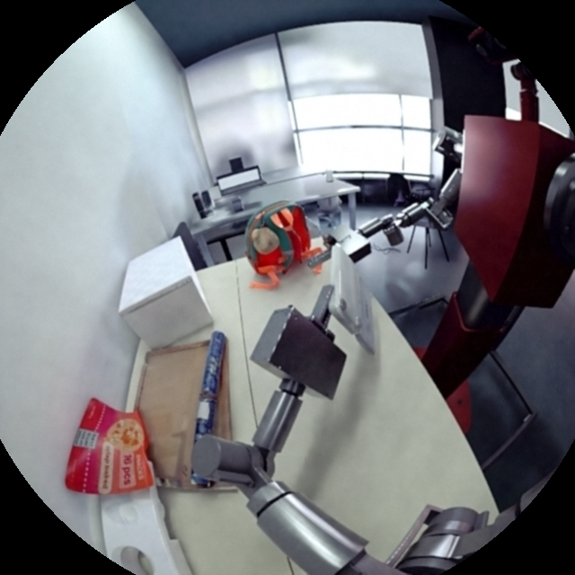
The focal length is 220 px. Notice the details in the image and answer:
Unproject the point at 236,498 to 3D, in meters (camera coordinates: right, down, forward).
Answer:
(-0.098, 0.406, 0.287)

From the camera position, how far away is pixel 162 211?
116.1 centimetres

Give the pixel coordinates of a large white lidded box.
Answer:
(181, 302)

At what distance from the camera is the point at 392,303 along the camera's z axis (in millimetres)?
1599

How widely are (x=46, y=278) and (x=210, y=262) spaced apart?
132.3 centimetres

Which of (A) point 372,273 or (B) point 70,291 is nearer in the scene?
(B) point 70,291

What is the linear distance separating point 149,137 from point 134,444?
1591 mm

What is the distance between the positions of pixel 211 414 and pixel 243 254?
4.779 ft

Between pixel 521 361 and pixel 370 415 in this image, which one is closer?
pixel 370 415

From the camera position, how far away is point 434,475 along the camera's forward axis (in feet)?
0.819

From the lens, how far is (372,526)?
0.209 metres

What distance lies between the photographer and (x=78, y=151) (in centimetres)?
41.5

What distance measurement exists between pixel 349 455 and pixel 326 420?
0.300 ft

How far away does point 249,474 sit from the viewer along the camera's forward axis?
0.612ft

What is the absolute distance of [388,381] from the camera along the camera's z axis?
1.431ft

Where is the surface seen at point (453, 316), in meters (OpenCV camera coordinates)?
(0.422, 0.074, 0.459)

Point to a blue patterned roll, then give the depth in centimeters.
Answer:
(205, 420), 37.7 centimeters

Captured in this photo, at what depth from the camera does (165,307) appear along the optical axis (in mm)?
558

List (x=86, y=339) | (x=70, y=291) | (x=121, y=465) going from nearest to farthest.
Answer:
(x=121, y=465), (x=70, y=291), (x=86, y=339)

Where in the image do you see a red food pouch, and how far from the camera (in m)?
(120,465), 0.260 m
